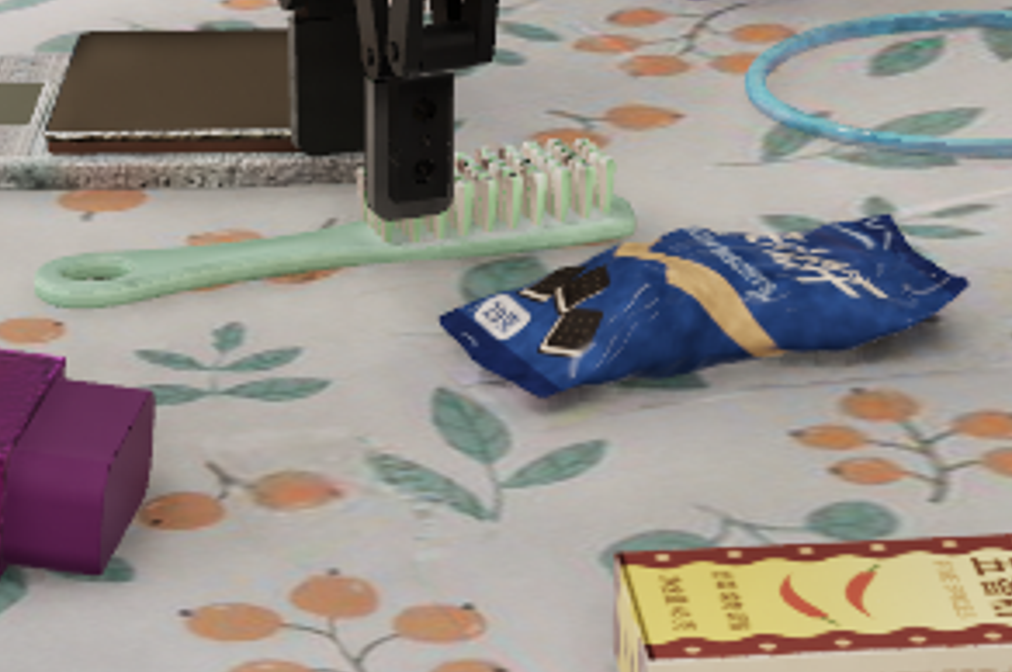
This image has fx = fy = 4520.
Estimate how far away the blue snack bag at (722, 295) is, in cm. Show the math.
Real span ≈ 12.0 cm
Opposite edges: (454, 336), (935, 264)
Apparent span = √((935 − 454)² + (336 − 264)²) = 486 px
Depth = focal length × real span ÷ apparent span = 4520 × 12.0 ÷ 486 = 111.6 cm
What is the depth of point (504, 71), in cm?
134.6
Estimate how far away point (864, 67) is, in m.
1.328
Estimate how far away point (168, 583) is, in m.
1.004
